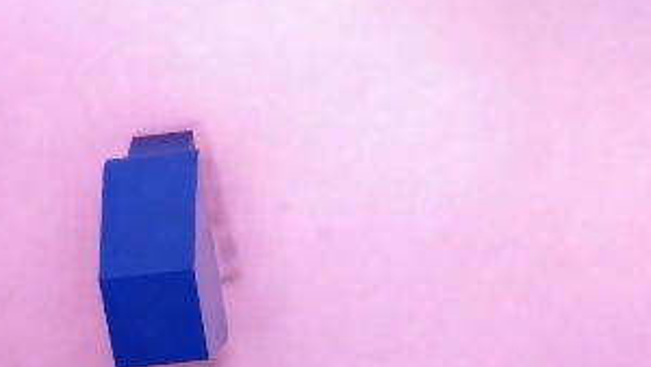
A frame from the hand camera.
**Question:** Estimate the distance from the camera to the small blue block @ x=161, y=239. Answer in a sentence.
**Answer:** It's roughly 0.15 m from the lens.

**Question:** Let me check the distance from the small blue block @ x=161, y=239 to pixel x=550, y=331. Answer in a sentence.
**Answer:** I get 0.05 m.

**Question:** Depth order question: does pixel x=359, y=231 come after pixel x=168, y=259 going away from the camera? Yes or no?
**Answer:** yes

